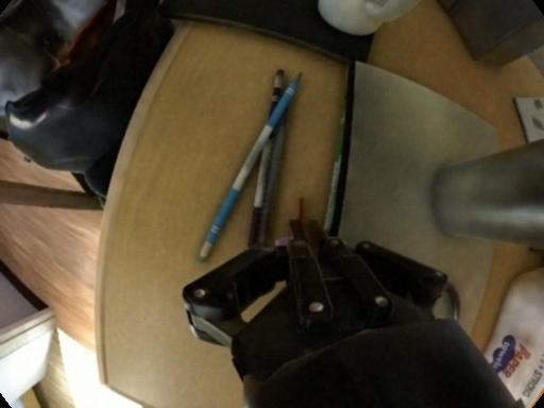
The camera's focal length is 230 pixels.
(1) What is the distance between the wooden chair at <18, 196> and the purple white pencil at <252, 234>, measured point to point? Give it in inches. Digits only.
Solution: 15.4
(2) What is the distance between the spot at <332, 207> and the spot at <35, 169>, measured point to point? Give it in inches. Digits only.
Solution: 69.7
(3) which is deeper the spot at <454, 60> or the spot at <51, 290>
Solution: spot at <51, 290>
(4) I'm wondering how far the spot at <376, 13> is from the spot at <454, 60>. Give it in inches. Digits only.
Solution: 8.4
(5) I'm trying to figure out if the spot at <374, 244> or the purple white pencil at <252, 234> is closer to the camera. Which?
Solution: spot at <374, 244>
(6) Give the depth of the wooden chair at <18, 196> relative to the camera. Give it in inches. Digits only.
Solution: 7.9
(7) Identify whichever of the spot at <332, 207> and the spot at <35, 169> lies farther from the camera.
Solution: spot at <35, 169>
(8) What is the distance between the camera and the spot at <376, 13>? Give it in inches. Digits only.
Solution: 4.6
